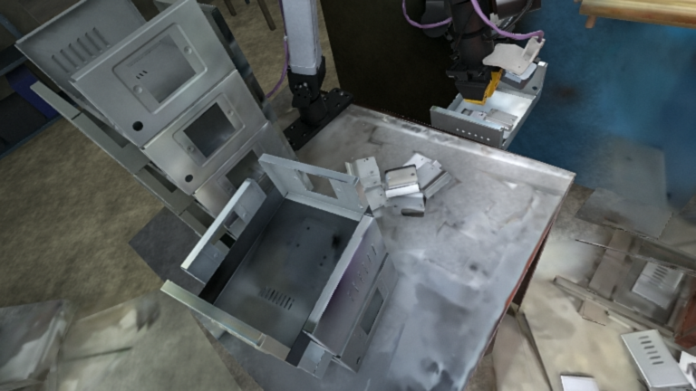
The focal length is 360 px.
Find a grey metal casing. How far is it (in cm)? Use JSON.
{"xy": [292, 249], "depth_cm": 50.3}
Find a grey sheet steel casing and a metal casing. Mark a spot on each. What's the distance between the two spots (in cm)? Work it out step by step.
Grey sheet steel casing: at (173, 153), depth: about 44.0 cm
Metal casing: at (345, 282), depth: about 40.5 cm
Difference in the image plane: about 25.9 cm
Depth difference = 44.0 - 40.5 = 3.5 cm
Distance = sqrt(difference in the image plane^2 + depth difference^2) = sqrt(25.9^2 + 3.5^2) = 26.1 cm
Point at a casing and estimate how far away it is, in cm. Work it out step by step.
Position in the image: (359, 347)
Opposite edges: (342, 366), (395, 268)
Apparent span = sqrt((395 - 342)^2 + (366 - 268)^2) = 111 px
Real span: about 15.6 cm
Distance = focal length * real span / apparent span = 360 * 15.6 / 111 = 50.6 cm
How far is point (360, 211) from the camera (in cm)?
50.2
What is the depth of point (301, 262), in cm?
48.7
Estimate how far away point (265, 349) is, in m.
0.346
